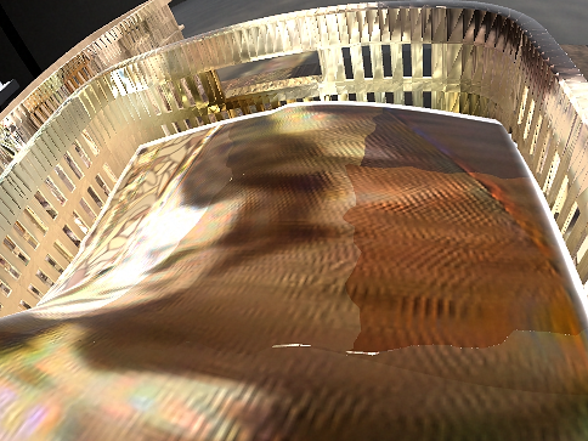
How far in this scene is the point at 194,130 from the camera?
0.294 metres

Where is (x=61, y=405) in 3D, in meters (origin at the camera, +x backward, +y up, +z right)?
(-0.078, -0.048, -0.062)

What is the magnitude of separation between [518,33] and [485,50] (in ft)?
0.120

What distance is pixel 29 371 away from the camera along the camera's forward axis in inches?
3.54

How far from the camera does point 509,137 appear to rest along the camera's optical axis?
0.676 ft

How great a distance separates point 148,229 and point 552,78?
0.737ft

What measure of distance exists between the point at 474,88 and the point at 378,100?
0.233 feet

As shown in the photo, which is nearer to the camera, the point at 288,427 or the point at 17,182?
the point at 288,427

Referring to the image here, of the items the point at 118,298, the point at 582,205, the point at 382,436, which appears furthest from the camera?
the point at 118,298

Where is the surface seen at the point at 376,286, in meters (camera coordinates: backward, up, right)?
(-0.117, -0.021, 0.026)

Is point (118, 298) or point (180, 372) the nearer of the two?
point (180, 372)

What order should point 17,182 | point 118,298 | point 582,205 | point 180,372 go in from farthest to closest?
point 17,182 → point 118,298 → point 582,205 → point 180,372

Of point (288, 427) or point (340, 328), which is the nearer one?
point (288, 427)

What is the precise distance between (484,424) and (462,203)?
0.345 feet

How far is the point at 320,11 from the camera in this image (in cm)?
22.4

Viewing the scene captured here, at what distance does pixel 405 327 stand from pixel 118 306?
0.345ft

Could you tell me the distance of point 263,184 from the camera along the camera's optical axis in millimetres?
184

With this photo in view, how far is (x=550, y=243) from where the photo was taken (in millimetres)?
123

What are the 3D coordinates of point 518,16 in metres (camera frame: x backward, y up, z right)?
(-0.172, 0.122, 0.130)

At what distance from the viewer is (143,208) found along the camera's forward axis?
238 mm

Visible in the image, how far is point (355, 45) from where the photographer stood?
0.766 ft

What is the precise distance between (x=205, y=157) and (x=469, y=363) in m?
0.205

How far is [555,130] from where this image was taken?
133mm
